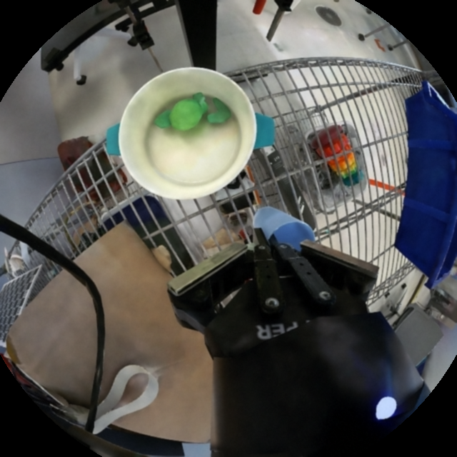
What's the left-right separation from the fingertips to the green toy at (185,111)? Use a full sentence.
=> I need to move sideways to line up with the green toy at (185,111), and the move is 7.3cm left.
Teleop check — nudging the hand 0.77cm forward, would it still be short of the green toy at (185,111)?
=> yes
